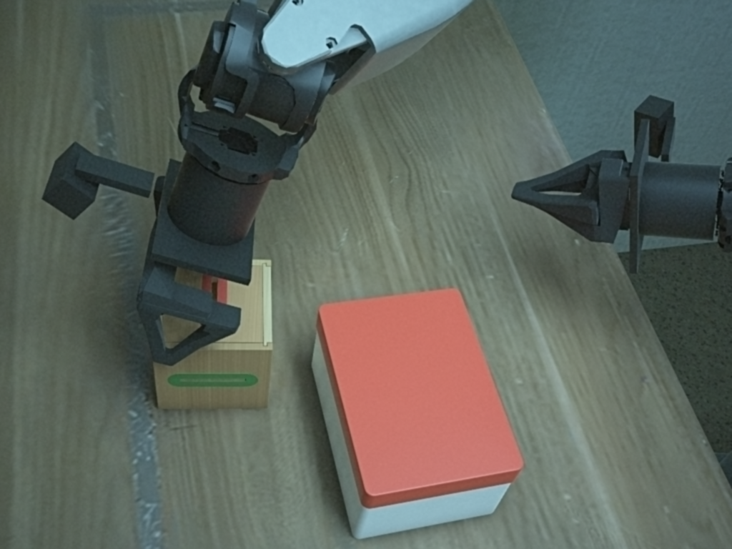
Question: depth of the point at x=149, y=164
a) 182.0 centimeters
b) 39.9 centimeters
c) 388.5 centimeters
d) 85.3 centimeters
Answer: d)

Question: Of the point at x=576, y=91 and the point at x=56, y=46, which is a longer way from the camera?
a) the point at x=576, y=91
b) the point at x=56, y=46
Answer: a)

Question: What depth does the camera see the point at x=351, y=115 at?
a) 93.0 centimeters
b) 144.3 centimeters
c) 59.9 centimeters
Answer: a)

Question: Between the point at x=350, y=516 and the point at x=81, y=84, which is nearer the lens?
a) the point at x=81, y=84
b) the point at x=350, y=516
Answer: b)

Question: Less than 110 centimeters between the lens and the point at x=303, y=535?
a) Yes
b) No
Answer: a)

